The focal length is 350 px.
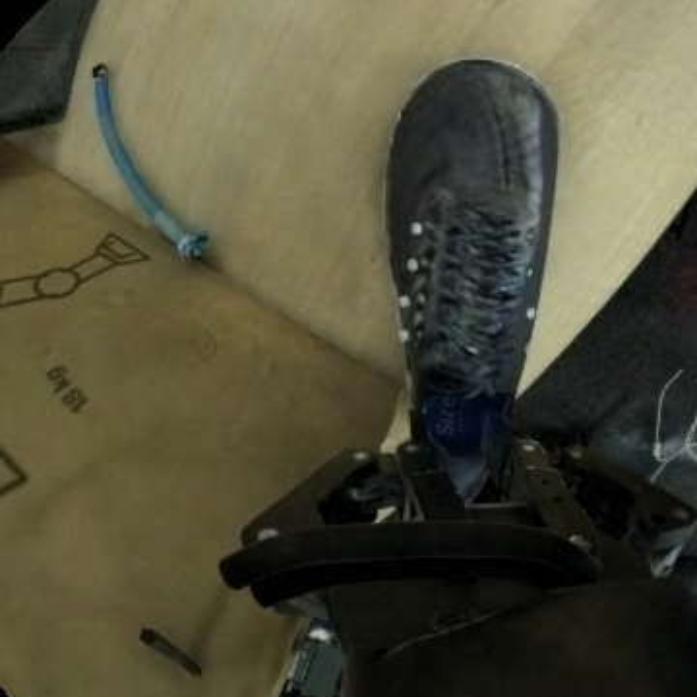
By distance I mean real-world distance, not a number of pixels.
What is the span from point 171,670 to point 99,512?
62 millimetres

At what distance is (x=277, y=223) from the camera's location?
8.53 inches

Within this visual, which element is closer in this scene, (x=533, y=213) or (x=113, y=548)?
(x=113, y=548)

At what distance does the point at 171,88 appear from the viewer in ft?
0.622

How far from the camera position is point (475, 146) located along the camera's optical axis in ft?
0.391

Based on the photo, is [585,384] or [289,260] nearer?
[289,260]

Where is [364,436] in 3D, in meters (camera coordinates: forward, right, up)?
(0.191, 0.009, -0.049)

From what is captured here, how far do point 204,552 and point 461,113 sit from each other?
196mm

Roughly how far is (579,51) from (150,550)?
29.5 cm

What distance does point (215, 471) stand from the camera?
138 mm

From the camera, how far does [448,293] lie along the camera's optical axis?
13.5cm

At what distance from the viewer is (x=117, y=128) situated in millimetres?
219

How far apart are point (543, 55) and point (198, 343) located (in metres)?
0.243

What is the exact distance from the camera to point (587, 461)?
99mm

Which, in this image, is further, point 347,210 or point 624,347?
point 624,347

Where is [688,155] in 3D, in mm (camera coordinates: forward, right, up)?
(107, 178, 113)

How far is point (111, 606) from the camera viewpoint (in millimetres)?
78

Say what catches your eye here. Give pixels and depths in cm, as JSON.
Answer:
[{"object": "blue cord", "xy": [194, 241], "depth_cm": 22.2}, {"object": "sneaker", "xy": [469, 181], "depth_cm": 12.6}]
